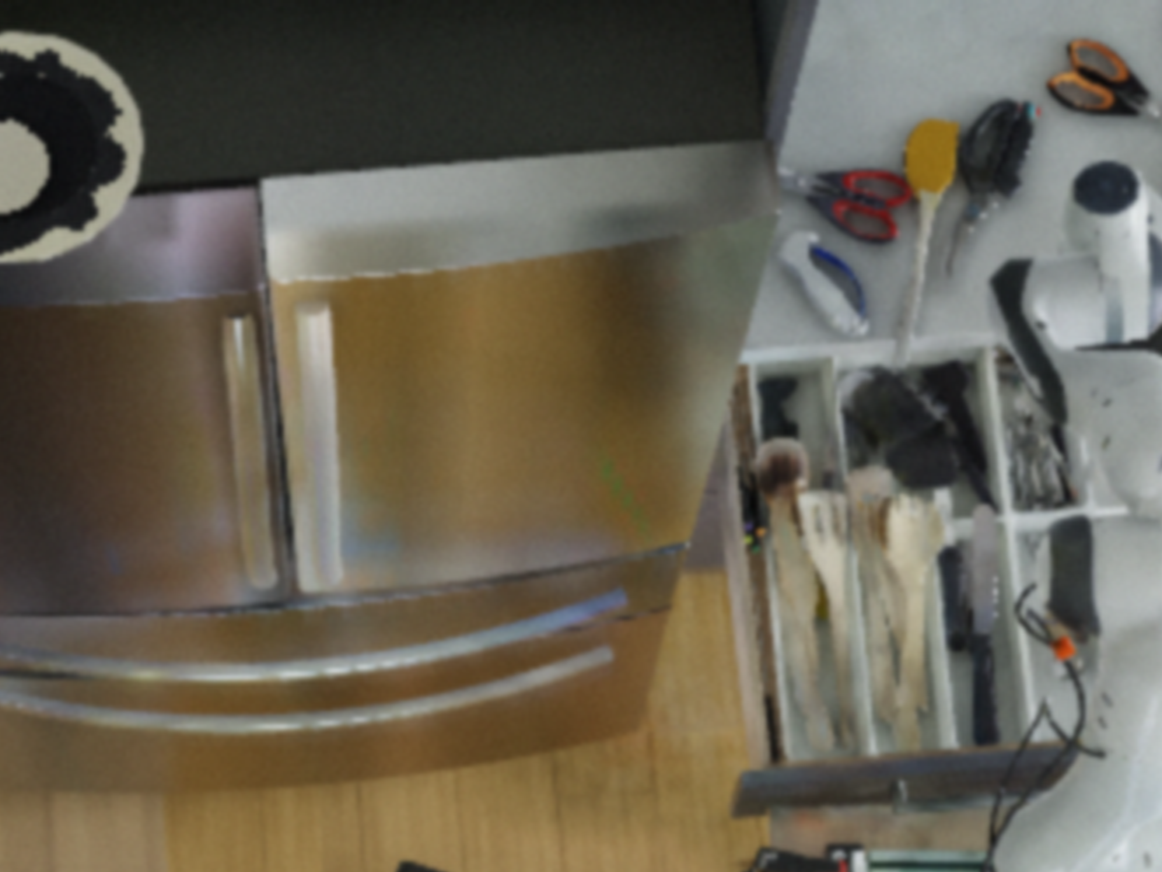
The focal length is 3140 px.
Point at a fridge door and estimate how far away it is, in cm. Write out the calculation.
Location: (414, 358)
Edges: (280, 386), (741, 350)
Apparent size = √((741 − 280)² + (386 − 350)²) = 462 px
Real size ≈ 44.5 cm
Distance from the camera = focal length × real size / apparent size = 3140 × 44.5 / 462 = 302.4 cm
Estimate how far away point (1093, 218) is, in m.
3.202
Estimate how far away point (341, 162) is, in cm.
272.4
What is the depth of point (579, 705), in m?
4.138
